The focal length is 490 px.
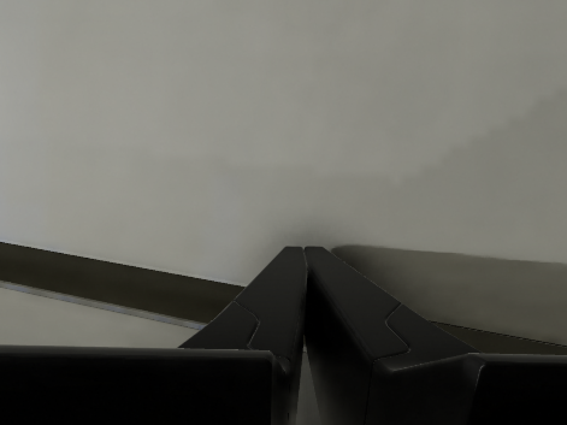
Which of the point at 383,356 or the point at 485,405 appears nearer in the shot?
the point at 485,405

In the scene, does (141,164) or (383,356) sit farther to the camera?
(141,164)

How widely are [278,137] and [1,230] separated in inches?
3.28

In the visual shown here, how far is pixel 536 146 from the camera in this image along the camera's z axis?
98mm

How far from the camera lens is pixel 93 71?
114mm

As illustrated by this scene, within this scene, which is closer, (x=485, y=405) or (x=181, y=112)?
(x=485, y=405)

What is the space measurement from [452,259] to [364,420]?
53 millimetres

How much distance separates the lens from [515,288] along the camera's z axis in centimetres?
10.5

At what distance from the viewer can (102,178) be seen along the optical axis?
0.395 ft

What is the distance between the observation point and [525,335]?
10.7cm

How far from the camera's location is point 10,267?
15.9 cm

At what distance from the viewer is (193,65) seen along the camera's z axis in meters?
0.11

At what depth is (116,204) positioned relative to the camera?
0.12 metres

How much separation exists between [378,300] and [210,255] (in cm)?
5.3

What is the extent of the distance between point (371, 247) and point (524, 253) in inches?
1.20

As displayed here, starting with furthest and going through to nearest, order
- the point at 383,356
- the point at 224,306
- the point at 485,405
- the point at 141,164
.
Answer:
the point at 224,306 → the point at 141,164 → the point at 383,356 → the point at 485,405

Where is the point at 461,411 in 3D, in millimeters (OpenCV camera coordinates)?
(14, 16, 39)

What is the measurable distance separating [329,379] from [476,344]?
2.77 inches

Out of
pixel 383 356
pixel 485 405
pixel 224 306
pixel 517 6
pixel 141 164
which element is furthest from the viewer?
pixel 224 306

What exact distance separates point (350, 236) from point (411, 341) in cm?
4.7

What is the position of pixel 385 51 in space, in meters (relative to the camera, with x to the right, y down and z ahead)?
(0.020, -0.032, 0.100)

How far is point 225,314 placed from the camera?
0.230 feet

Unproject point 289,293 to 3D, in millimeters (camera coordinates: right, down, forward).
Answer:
(1, 13, 79)
